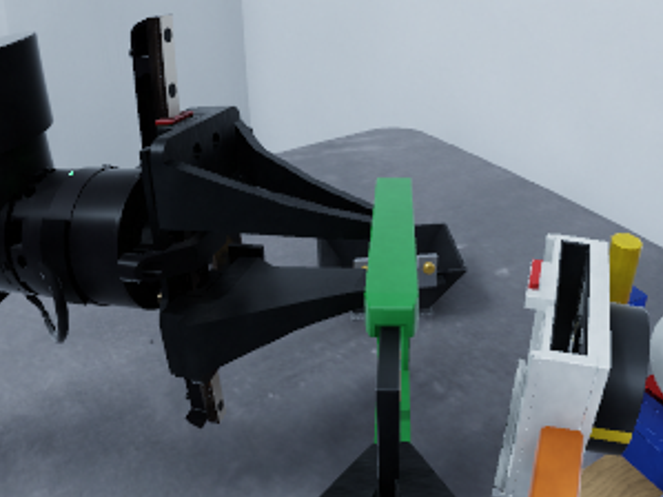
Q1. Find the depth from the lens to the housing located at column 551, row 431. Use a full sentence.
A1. Relative to the camera, the housing located at column 551, row 431 sits at a depth of 19.0 centimetres.

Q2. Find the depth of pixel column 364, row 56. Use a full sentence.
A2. Relative to the camera, pixel column 364, row 56 sits at a depth of 107.4 centimetres.

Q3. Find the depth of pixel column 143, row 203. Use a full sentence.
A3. Relative to the camera, pixel column 143, row 203 sits at a depth of 22.8 centimetres.

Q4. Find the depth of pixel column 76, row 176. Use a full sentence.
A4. Relative to the camera, pixel column 76, row 176 sits at a depth of 22.9 centimetres.

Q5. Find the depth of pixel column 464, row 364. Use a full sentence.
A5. Relative to the camera, pixel column 464, row 364 sits at a depth of 46.0 centimetres.

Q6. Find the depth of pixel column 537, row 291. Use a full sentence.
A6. Relative to the camera, pixel column 537, row 291 sits at a depth of 20.3 centimetres.

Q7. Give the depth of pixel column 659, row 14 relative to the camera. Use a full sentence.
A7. Measured from the camera, pixel column 659, row 14 is 55.5 centimetres away.

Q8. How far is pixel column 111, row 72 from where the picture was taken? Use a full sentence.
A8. Seen from the camera, pixel column 111, row 72 lies at a depth of 138.2 centimetres.

